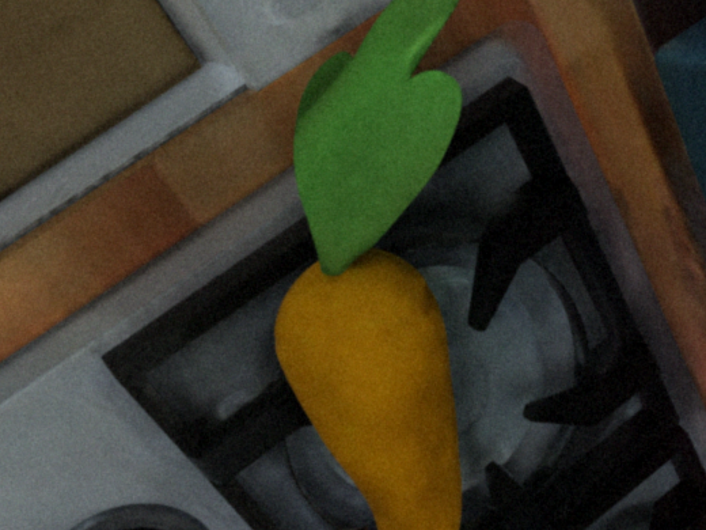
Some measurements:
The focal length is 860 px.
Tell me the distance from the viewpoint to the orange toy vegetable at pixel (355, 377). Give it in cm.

~20.3 cm

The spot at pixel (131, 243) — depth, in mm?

~247 mm

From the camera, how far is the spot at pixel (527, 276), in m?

~0.271 m

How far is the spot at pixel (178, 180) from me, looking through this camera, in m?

~0.247 m

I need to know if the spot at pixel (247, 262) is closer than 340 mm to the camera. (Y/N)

Y

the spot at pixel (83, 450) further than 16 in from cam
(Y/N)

N

